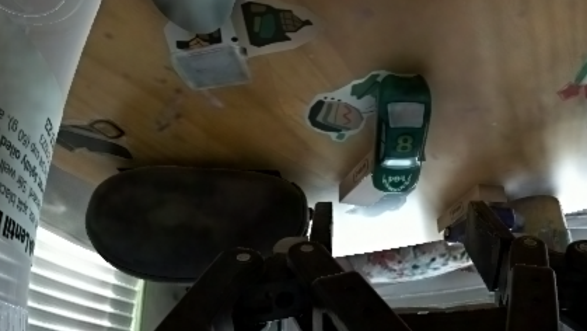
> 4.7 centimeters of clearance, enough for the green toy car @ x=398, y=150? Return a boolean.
true
